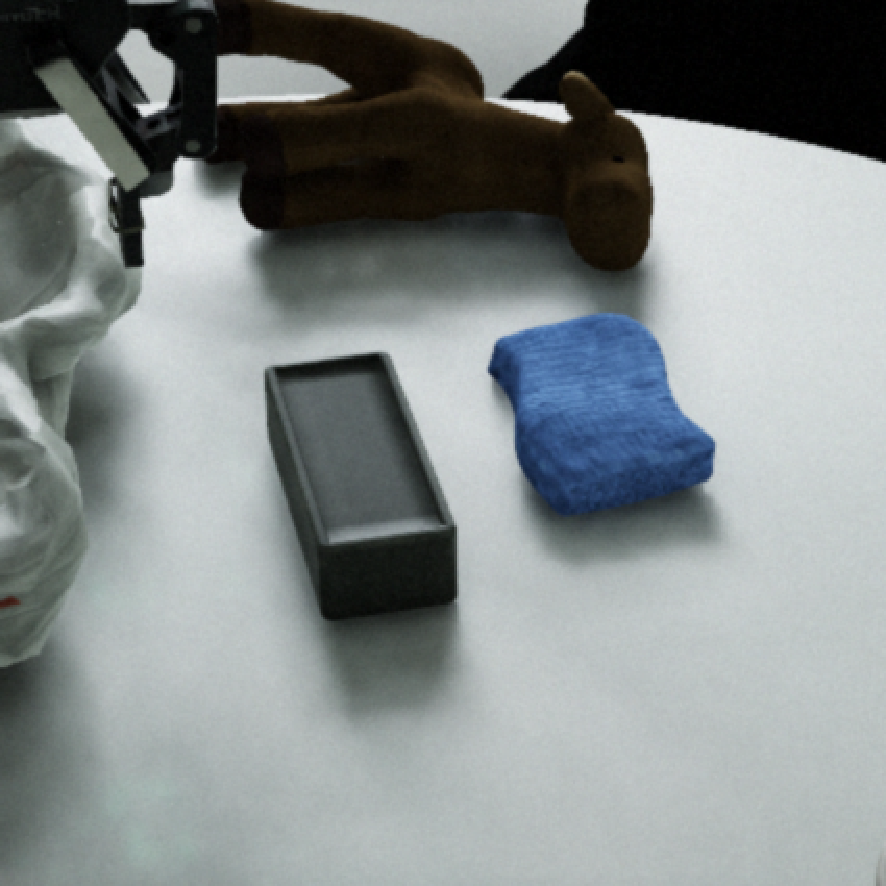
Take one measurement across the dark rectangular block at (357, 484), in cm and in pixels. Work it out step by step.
Real span ~ 5.7 cm
Edges: (287, 506), (431, 462)
Span in pixels = sqrt((431 - 287)**2 + (506 - 462)**2) = 151 px
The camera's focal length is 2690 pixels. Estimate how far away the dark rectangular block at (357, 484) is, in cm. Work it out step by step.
Distance = focal length * real span / span in pixels = 2690 * 5.7 / 151 = 101.5 cm
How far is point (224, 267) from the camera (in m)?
1.142
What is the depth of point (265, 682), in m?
0.901
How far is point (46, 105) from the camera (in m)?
0.914
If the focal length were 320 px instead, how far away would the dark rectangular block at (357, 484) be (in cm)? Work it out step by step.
Distance = focal length * real span / span in pixels = 320 * 5.7 / 151 = 12.1 cm
